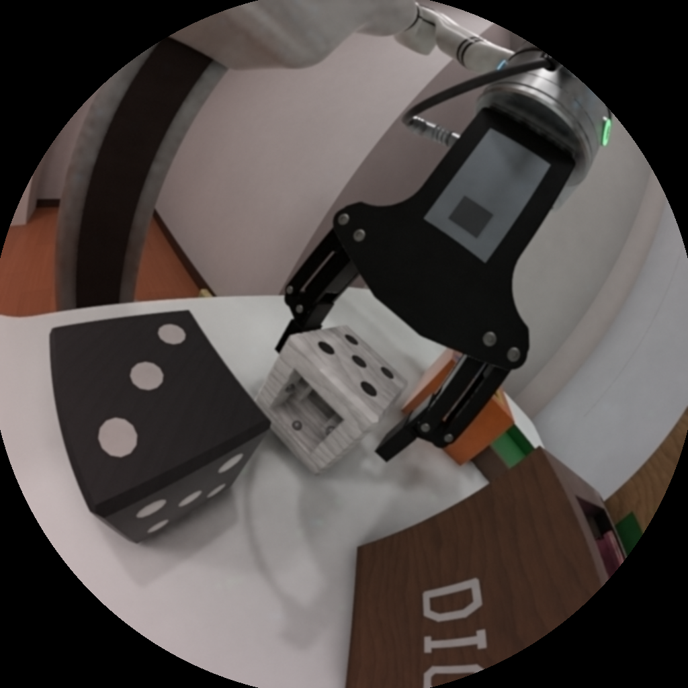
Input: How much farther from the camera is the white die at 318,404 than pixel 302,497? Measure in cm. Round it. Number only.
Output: 3
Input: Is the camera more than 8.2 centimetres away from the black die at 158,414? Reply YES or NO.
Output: NO.
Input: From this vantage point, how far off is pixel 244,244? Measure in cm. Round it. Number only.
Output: 116
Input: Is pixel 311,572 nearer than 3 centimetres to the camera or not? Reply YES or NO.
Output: NO.
